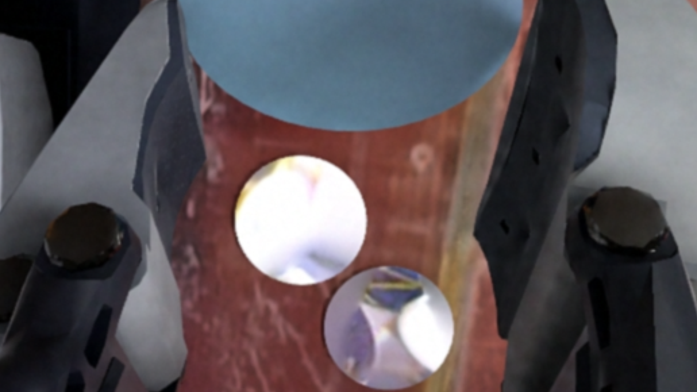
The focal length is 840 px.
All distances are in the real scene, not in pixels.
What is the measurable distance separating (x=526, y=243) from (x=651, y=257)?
42 millimetres

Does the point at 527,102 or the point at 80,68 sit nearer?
the point at 527,102

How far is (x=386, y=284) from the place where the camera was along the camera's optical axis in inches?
13.28

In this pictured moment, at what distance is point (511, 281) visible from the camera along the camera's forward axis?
0.126 metres

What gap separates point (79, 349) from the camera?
3.04 inches

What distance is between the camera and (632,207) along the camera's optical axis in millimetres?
80

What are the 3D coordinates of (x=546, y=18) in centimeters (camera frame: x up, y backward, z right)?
(2.1, -9.7, 2.3)

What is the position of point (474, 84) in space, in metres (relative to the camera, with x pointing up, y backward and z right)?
(0.018, -0.138, 0.021)

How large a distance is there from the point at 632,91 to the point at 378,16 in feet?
0.171

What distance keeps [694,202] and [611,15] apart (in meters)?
0.021

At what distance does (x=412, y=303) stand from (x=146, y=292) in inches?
10.02

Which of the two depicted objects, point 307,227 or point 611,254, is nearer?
point 611,254

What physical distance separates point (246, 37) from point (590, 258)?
0.233ft

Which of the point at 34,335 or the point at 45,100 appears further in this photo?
the point at 45,100

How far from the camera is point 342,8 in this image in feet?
0.409

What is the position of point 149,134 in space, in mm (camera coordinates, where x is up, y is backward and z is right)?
(8, -103, -25)

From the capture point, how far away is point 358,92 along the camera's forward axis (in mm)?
140

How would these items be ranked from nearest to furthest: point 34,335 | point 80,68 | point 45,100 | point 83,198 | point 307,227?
point 34,335, point 83,198, point 307,227, point 45,100, point 80,68

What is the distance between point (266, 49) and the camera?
0.433ft

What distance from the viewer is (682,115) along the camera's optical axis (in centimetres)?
8.2

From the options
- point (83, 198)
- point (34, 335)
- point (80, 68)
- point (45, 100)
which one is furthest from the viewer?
point (80, 68)

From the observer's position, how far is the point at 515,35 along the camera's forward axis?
0.129 meters
